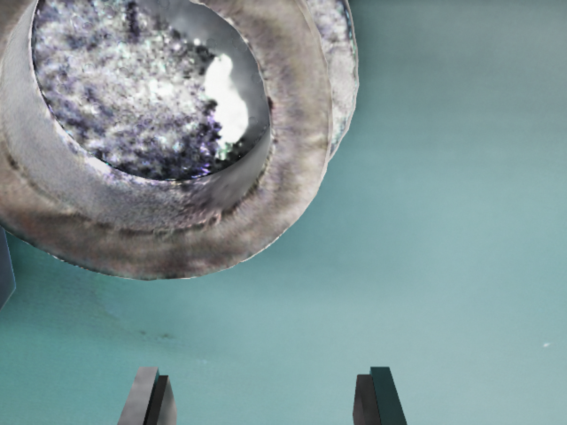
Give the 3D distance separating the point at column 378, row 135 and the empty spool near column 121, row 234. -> Estimated: 8.8cm.
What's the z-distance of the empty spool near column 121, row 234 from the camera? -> Around 13.7cm.
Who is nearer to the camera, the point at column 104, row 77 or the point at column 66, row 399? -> The point at column 104, row 77, it seems.
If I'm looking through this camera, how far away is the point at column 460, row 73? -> It's roughly 16.0cm from the lens.
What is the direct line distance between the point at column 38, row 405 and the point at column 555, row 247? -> approx 23.4cm
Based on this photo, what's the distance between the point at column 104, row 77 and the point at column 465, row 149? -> Just about 11.8cm.
